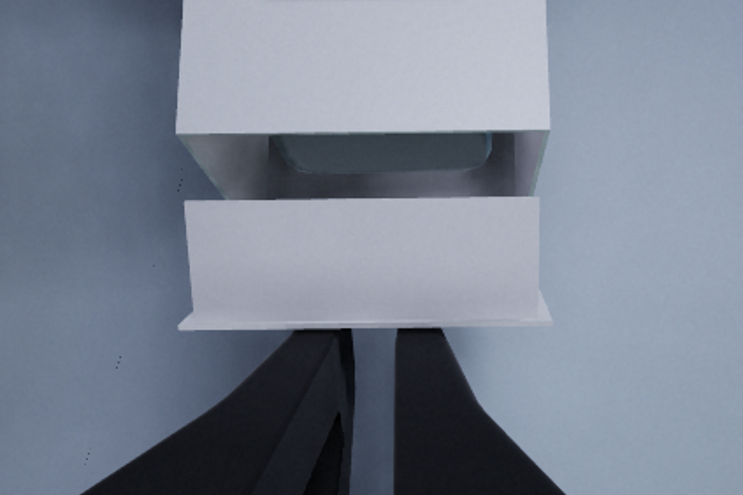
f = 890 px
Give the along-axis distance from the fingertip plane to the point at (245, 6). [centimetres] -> 1.1 centimeters
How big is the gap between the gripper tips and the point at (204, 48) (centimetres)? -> 4.1 centimeters
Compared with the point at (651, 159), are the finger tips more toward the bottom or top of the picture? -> Bottom
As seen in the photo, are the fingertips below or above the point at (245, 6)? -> Below
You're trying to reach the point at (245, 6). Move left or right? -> Left
